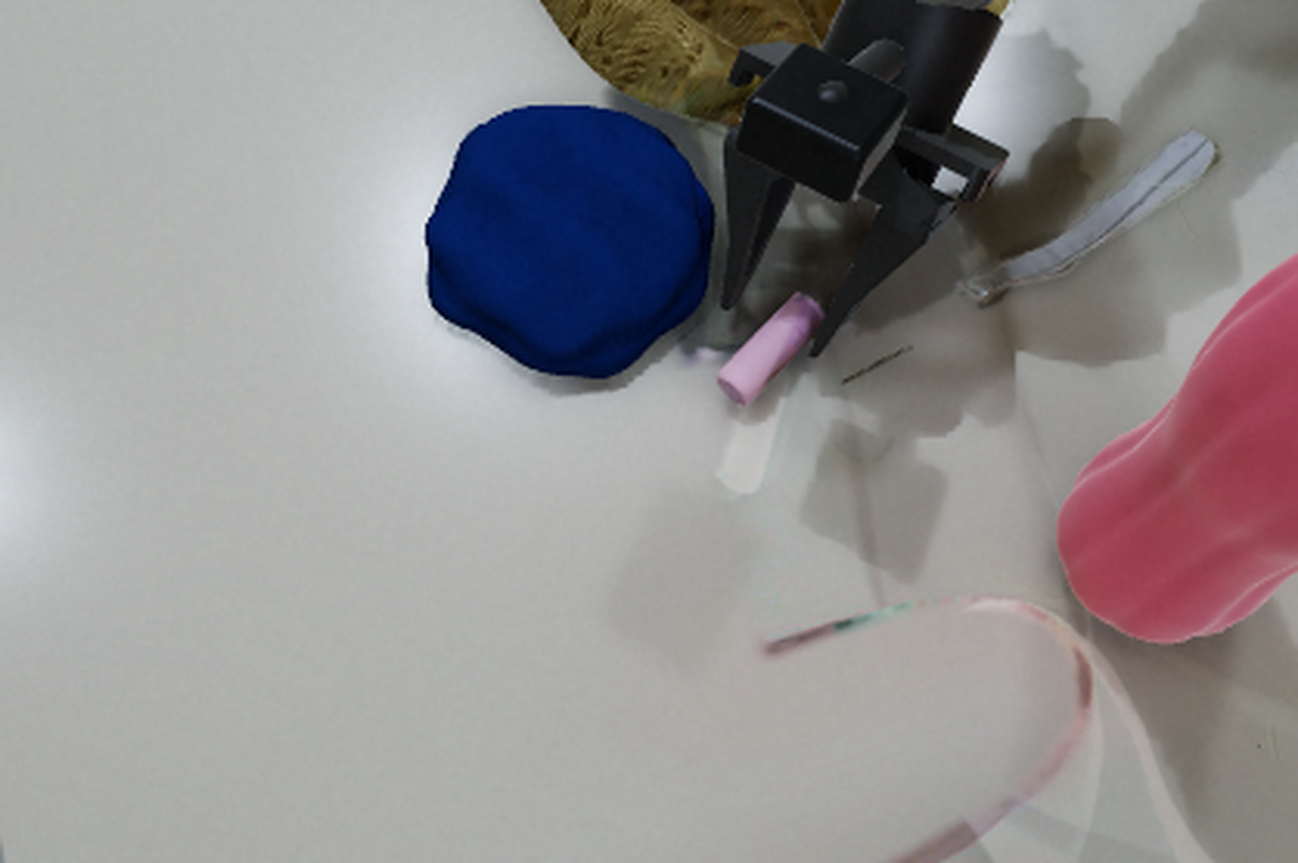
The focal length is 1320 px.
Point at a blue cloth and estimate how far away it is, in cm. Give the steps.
Pixel: (576, 231)
Edge pixels: (444, 183), (704, 295)
Size in the image = √((704 - 444)² + (295 - 183)²) = 283 px
Physical size ≈ 11.9 cm
Depth = focal length · physical size / size in the image = 1320 · 11.9 / 283 = 55.5 cm
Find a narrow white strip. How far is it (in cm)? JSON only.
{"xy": [1187, 153], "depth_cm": 58.4}
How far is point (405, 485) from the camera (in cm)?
51.9
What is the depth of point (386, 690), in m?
0.489
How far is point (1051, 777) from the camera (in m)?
0.482
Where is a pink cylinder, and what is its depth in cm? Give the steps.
Pixel: (793, 321)
Edge pixels: (726, 394), (816, 304)
Size in the image = √((816 - 726)² + (394 - 304)²) = 127 px
Physical size ≈ 5.2 cm
Depth = focal length · physical size / size in the image = 1320 · 5.2 / 127 = 54.0 cm
